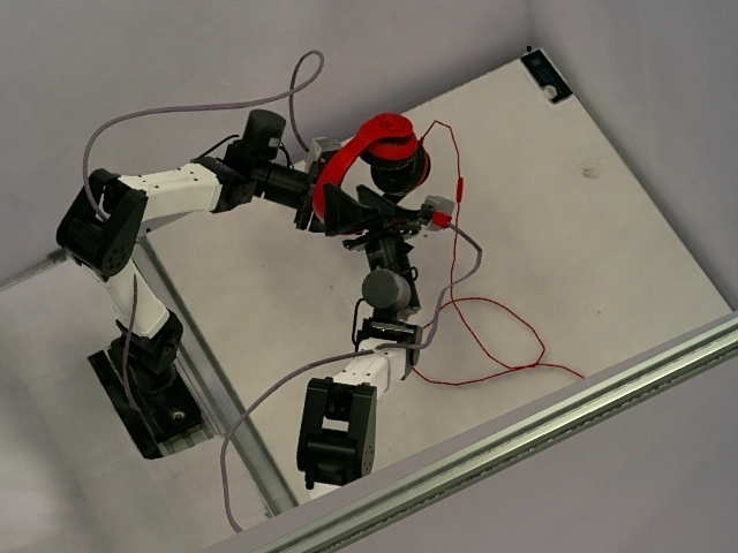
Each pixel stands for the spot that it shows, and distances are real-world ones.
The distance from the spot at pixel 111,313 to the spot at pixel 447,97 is 65 cm.
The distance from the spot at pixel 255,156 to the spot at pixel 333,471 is 60 cm.
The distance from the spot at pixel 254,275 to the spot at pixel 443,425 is 42 cm.
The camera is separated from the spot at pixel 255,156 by 429 cm.
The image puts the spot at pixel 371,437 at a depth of 390 cm.
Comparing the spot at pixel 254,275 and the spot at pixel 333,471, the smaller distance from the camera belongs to the spot at pixel 333,471.
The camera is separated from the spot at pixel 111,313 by 452 cm.
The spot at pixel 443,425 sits 432 cm from the camera.
